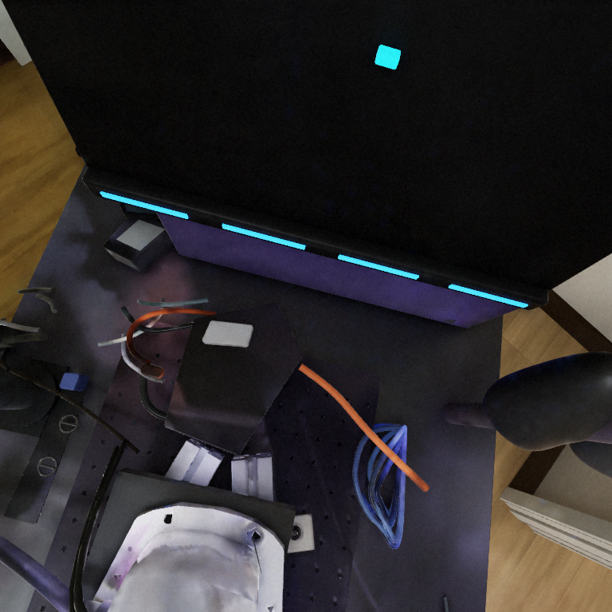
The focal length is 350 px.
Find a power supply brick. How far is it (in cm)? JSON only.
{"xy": [137, 238], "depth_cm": 41.9}
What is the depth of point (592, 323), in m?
1.195
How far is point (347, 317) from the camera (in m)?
0.464
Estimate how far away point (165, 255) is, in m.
0.458
